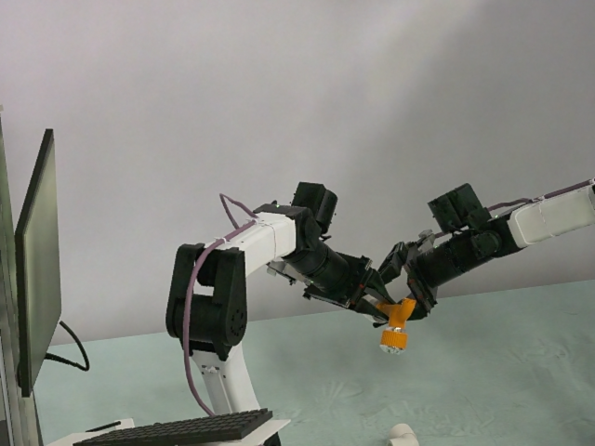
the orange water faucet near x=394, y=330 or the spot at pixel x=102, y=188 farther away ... The spot at pixel x=102, y=188
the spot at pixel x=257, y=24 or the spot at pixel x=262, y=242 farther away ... The spot at pixel x=257, y=24
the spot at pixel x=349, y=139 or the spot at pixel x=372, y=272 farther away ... The spot at pixel x=349, y=139
